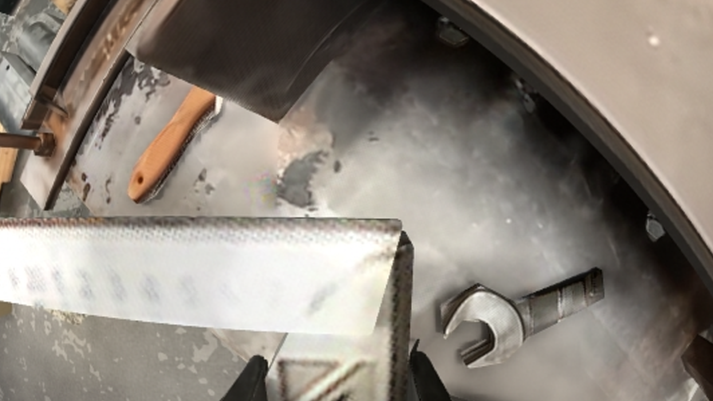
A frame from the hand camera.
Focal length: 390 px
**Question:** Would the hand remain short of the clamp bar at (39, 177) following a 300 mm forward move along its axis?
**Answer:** No

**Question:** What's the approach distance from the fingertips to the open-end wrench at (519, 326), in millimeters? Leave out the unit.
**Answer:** 100

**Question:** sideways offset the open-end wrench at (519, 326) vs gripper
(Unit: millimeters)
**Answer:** 116 to the right

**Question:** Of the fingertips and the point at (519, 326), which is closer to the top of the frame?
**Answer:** The point at (519, 326)

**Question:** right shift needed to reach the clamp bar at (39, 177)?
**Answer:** No

